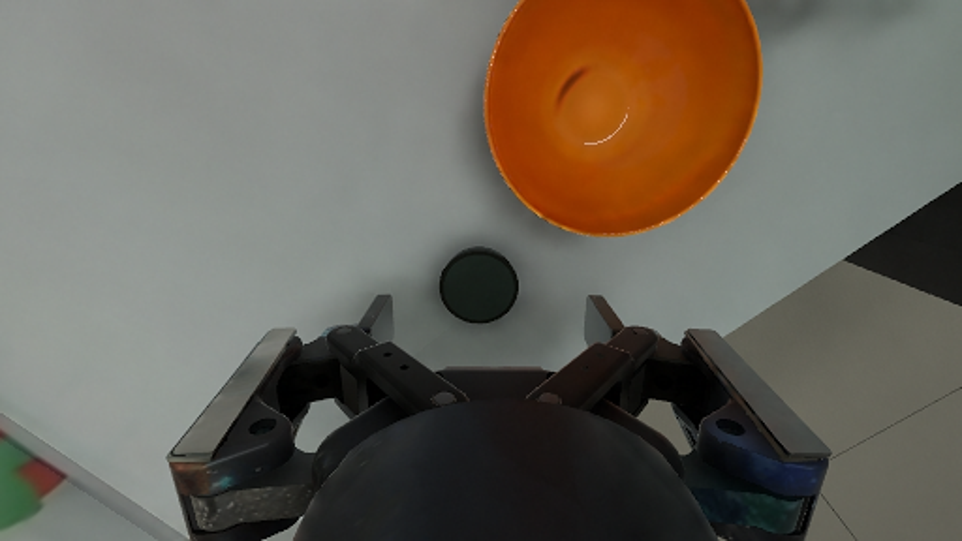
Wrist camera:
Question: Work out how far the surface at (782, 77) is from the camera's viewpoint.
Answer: 22.1 centimeters

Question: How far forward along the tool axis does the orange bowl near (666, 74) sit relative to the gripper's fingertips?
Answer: 4.0 centimeters

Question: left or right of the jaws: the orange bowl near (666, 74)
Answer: right

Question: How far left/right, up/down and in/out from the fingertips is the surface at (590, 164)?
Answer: right by 5.5 centimeters; up by 6.1 centimeters; forward by 4.6 centimeters

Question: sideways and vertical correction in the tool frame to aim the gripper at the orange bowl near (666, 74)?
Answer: right by 8.7 centimeters; up by 10.4 centimeters

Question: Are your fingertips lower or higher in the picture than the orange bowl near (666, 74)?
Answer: lower

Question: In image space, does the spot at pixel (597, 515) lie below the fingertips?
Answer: yes

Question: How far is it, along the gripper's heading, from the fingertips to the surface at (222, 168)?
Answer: 5.6 centimeters

